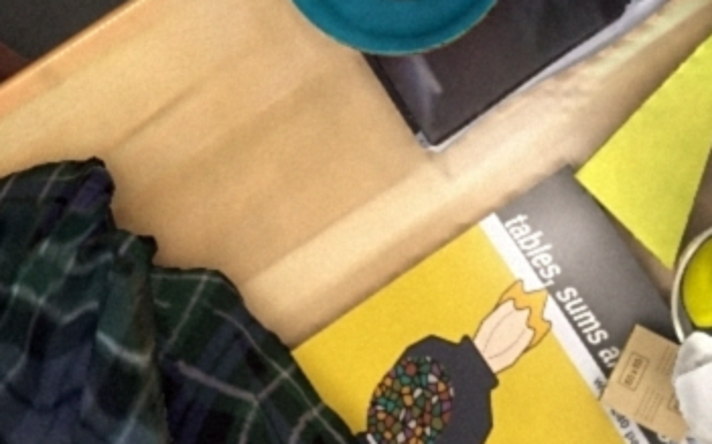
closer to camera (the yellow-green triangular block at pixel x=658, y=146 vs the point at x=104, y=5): The yellow-green triangular block at pixel x=658, y=146.
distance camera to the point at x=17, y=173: 88 cm.
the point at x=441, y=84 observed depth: 80 cm.
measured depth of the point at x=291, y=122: 87 cm.
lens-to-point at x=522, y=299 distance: 85 cm.
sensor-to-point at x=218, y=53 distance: 88 cm.
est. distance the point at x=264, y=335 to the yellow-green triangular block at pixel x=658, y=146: 25 cm.
